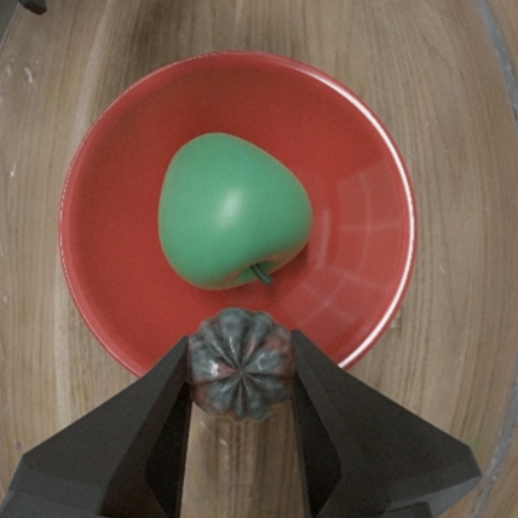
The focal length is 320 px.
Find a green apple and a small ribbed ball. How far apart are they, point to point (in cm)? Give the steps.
Green apple: pixel (242, 240), depth ~ 11.3 cm
Small ribbed ball: pixel (220, 369), depth ~ 9.6 cm
Difference in the image plane ~ 4.1 cm
Depth difference = 11.3 - 9.6 = 1.7 cm
Distance = sqrt(difference in the image plane**2 + depth difference**2) = sqrt(4.1**2 + 1.7**2) = 4.4 cm
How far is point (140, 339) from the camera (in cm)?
14.2
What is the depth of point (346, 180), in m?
0.15
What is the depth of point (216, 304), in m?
0.17
